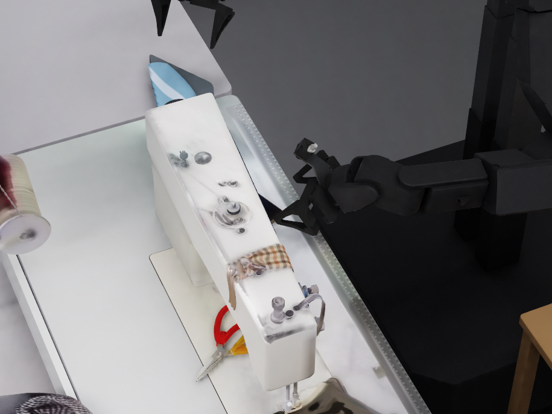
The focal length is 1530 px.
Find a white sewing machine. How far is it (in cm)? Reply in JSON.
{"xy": [272, 381], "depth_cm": 226.4}
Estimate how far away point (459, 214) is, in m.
3.274
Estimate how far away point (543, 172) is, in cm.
249.4
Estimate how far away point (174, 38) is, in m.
2.983
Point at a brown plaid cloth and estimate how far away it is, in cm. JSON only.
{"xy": [250, 266], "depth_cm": 226.7}
